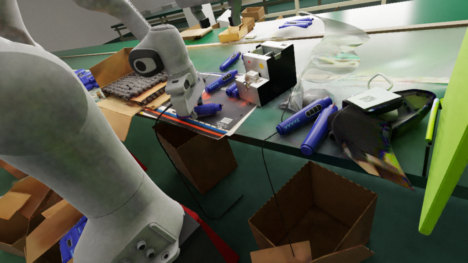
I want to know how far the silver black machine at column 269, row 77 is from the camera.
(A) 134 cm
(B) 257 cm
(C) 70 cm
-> C
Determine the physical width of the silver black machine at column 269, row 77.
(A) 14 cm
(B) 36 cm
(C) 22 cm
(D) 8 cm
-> C
